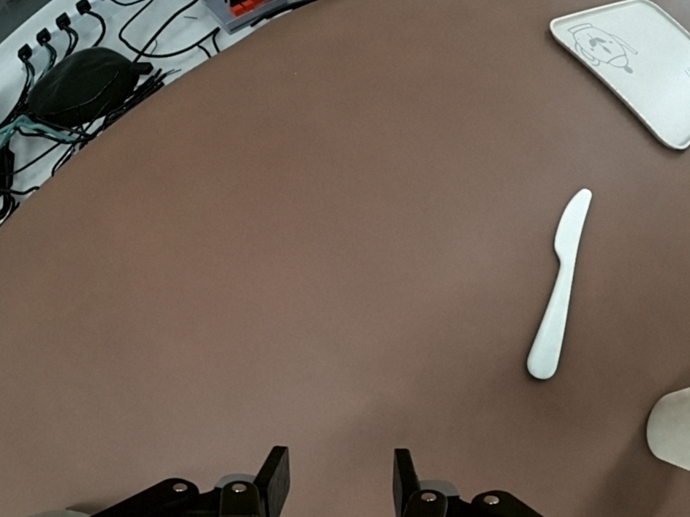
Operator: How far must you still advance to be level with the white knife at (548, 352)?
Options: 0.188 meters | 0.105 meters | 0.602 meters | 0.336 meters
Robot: 0.105 meters
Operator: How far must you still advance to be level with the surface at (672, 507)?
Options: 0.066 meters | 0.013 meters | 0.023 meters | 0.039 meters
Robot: 0.066 meters
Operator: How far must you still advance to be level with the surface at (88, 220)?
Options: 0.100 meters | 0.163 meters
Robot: 0.163 meters
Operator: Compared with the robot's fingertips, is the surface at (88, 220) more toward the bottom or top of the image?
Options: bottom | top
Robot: top
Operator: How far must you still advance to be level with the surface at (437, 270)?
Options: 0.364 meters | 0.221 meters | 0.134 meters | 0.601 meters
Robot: 0.134 meters
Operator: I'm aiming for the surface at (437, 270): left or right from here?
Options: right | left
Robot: right
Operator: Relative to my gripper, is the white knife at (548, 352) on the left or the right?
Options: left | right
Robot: right
